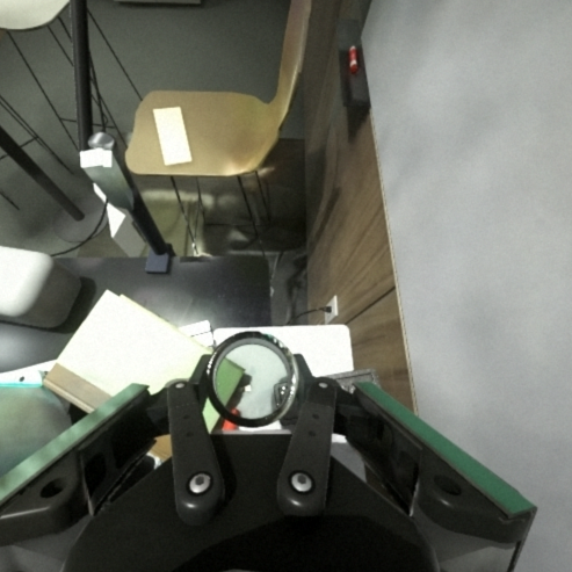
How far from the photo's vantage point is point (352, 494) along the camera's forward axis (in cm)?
5.9

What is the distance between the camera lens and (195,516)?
1.74 inches

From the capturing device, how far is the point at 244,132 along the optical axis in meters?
0.900

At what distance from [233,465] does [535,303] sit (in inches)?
14.65

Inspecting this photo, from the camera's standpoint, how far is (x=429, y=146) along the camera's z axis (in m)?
0.527

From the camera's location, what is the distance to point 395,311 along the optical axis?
567 mm

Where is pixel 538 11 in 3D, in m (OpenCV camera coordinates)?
(0.275, -0.301, 0.367)

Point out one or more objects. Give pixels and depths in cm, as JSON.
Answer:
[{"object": "glass", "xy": [259, 386], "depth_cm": 17.9}, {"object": "paper", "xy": [169, 136], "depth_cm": 83.5}, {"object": "folded white sheet", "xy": [131, 237], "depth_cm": 133.2}, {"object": "chair", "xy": [241, 144], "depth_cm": 87.3}]

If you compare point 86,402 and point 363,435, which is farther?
point 86,402

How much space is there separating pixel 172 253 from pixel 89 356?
9.46 inches

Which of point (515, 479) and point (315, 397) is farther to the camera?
point (515, 479)

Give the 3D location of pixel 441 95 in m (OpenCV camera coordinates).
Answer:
(0.255, -0.318, 0.516)

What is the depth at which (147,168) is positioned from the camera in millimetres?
761

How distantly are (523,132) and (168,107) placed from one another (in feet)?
3.339

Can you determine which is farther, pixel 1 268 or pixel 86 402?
pixel 1 268

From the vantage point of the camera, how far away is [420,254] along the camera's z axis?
507 millimetres

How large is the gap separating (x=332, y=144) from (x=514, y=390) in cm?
119.6

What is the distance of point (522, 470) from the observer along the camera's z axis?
28.2 centimetres
